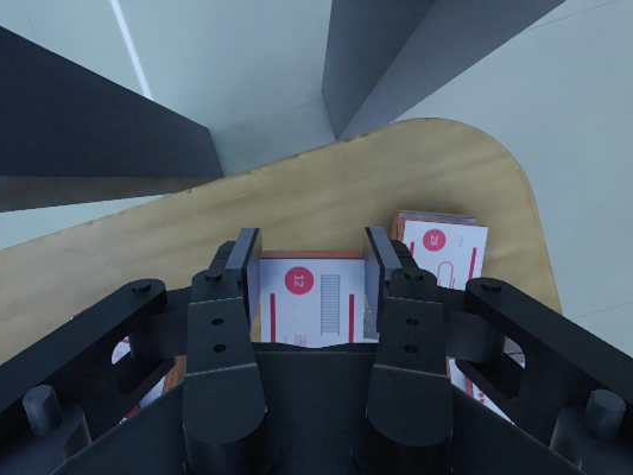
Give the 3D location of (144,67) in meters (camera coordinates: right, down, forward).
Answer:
(-0.461, -0.455, 1.098)

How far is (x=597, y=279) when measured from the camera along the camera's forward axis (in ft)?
4.002

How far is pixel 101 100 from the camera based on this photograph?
20.49 inches

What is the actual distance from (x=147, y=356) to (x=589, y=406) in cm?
9.8

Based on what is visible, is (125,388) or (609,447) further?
(125,388)

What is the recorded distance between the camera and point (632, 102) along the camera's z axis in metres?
1.136

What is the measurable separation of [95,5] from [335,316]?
125.8 centimetres

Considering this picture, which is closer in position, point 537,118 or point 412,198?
point 412,198

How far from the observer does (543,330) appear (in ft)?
0.303

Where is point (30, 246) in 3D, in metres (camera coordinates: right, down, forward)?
(-0.159, 0.005, 0.225)

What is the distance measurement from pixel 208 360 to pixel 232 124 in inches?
44.26

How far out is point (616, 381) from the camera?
78mm

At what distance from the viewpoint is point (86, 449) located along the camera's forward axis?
6.4 centimetres

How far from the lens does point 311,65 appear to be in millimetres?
1106

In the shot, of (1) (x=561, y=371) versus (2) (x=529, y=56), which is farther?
(2) (x=529, y=56)

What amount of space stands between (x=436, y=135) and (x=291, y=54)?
98.6 centimetres

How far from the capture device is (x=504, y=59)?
1.112 metres

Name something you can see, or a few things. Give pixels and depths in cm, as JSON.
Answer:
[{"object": "carton", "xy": [415, 214], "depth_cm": 21.1}]
